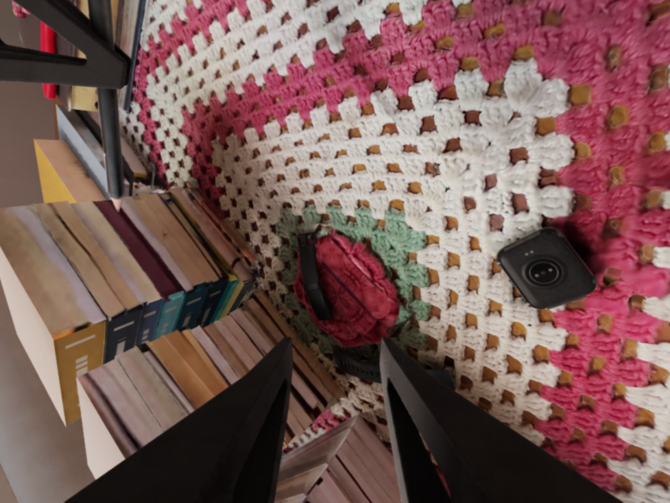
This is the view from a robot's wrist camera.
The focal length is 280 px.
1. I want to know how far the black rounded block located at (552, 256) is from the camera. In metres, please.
0.160
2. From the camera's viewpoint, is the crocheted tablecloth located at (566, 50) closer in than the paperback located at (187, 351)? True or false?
True
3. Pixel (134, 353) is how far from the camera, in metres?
0.212
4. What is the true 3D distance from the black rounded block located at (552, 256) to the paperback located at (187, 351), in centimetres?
27.3
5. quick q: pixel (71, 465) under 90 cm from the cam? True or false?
True
